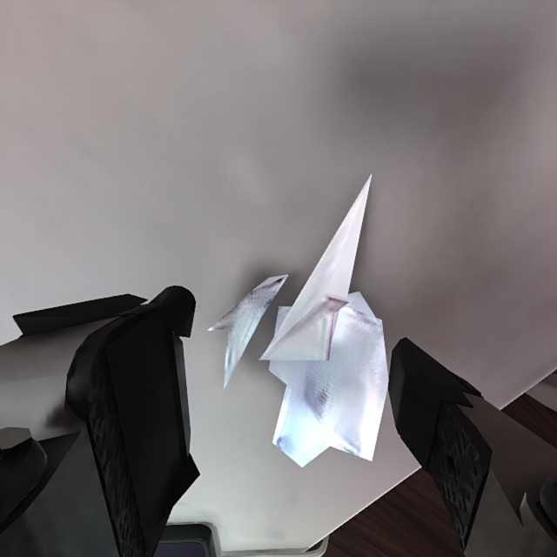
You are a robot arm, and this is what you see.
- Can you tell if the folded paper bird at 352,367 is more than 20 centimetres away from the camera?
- nope
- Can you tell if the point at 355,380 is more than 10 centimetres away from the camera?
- nope
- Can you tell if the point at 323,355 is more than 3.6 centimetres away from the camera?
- yep
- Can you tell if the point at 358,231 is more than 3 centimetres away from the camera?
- yep
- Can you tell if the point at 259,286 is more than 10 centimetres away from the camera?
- nope
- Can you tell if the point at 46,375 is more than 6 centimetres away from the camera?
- nope
